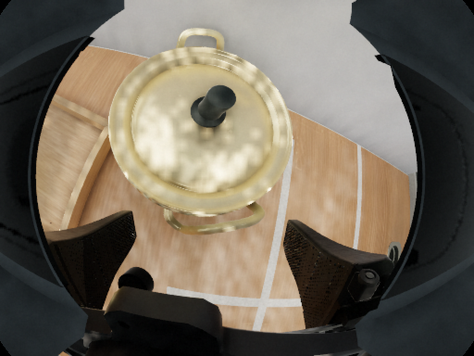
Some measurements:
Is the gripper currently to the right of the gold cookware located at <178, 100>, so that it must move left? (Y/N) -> Y
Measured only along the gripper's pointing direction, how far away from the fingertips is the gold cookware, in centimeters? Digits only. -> 5.6
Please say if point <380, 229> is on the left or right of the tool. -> right
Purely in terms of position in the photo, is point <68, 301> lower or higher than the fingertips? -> lower
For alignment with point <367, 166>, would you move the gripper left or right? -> right
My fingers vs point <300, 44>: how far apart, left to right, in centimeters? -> 9.1 right
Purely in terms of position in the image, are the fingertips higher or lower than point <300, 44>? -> lower
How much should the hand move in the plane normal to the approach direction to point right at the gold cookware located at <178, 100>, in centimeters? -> 2.8 left / 8.4 up
